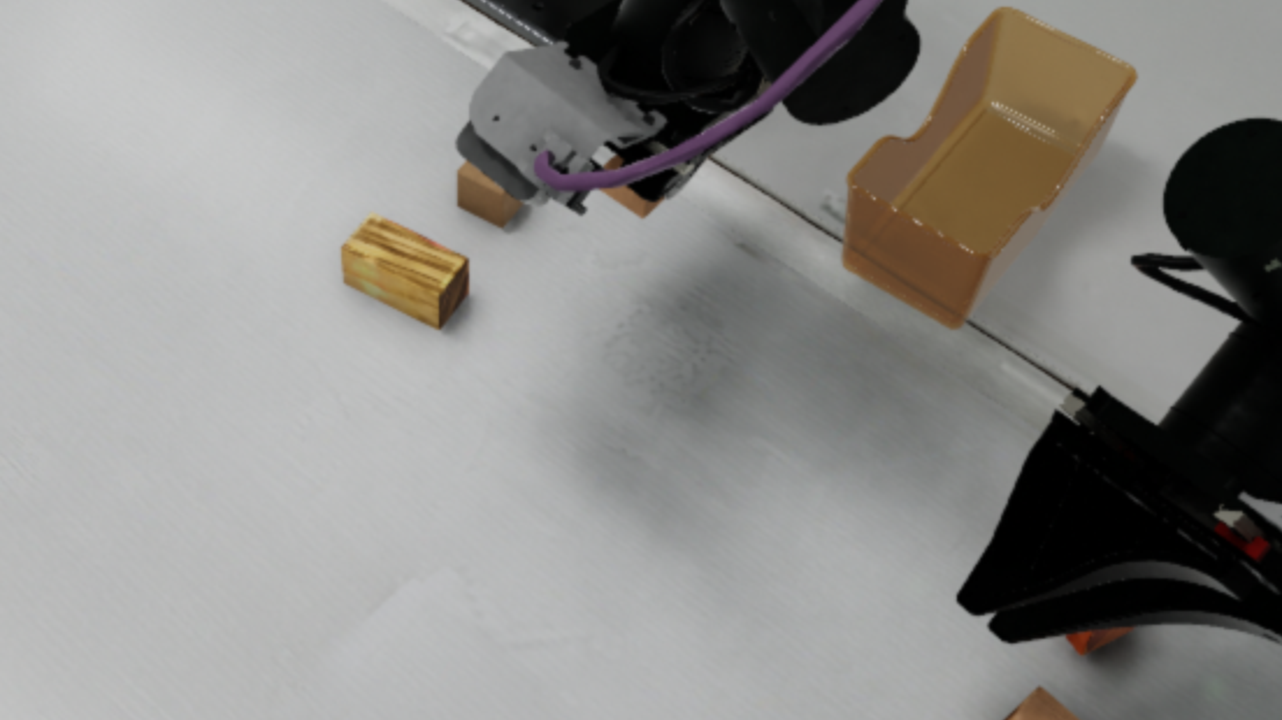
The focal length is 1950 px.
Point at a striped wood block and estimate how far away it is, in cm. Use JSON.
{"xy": [405, 265], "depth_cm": 97.2}
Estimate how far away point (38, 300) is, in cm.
99.7
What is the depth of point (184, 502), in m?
0.914
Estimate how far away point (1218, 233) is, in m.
0.685
